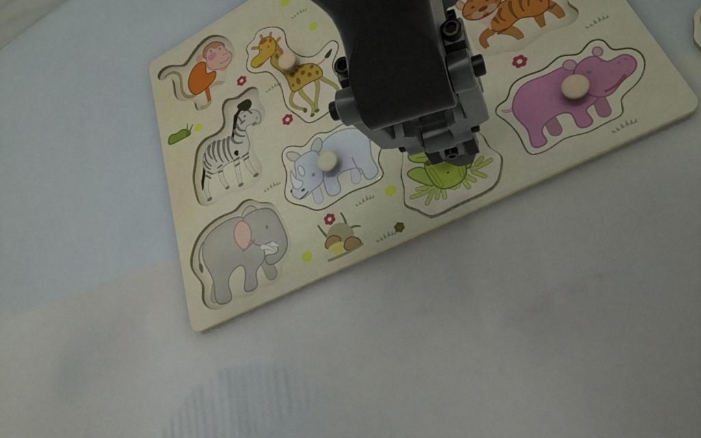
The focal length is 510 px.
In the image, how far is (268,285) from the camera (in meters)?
0.300

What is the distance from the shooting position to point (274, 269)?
0.301 meters

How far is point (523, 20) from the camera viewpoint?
0.286 meters

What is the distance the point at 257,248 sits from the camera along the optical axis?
0.310 m

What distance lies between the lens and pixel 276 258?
0.995ft

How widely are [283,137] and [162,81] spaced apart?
125 millimetres

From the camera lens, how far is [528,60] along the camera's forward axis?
0.275 m

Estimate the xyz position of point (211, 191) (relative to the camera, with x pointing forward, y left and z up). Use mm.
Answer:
(337, 91, 18)

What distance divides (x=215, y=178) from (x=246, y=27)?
11.3 cm

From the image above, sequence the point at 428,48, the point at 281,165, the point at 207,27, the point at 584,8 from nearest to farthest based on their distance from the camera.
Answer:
the point at 428,48
the point at 584,8
the point at 281,165
the point at 207,27

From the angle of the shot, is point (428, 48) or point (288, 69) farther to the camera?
point (288, 69)

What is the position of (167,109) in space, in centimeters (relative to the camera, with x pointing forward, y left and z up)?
(37.2, 13.2, 7.9)

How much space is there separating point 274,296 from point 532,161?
158 mm

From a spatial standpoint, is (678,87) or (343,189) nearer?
(678,87)

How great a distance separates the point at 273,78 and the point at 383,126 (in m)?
0.223

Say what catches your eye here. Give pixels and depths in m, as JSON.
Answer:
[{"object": "wooden puzzle board", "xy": [221, 175], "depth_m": 0.338}]

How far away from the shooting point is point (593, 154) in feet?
0.814

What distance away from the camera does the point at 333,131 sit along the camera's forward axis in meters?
0.310
